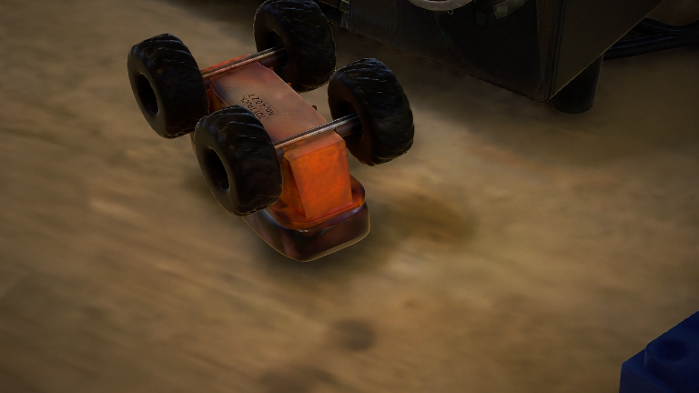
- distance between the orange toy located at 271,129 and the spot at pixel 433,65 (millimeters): 100
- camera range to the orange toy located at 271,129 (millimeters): 487
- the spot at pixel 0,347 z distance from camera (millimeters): 471
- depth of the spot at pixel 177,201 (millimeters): 519
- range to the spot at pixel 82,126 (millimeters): 549
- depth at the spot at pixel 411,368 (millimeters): 461
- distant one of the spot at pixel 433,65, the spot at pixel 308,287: spot at pixel 433,65
